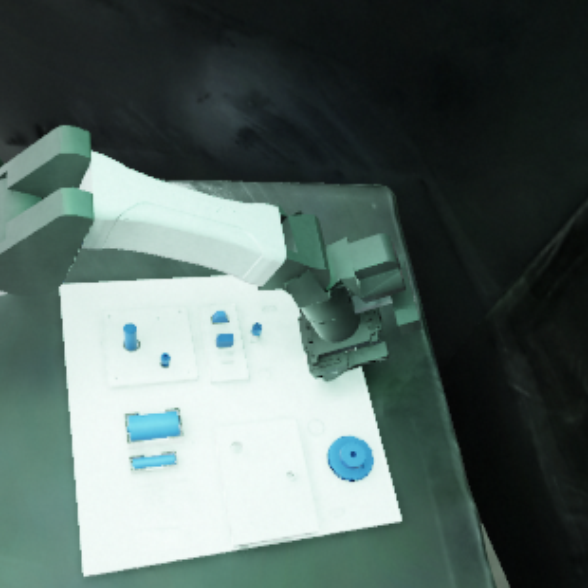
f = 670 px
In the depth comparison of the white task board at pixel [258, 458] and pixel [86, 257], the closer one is the white task board at pixel [258, 458].
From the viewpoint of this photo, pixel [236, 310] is 92.8 centimetres away.
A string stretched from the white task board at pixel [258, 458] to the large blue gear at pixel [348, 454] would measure 11.3 centimetres.
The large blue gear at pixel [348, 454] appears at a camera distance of 82.5 centimetres.
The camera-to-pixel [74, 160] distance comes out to 57.1 centimetres.
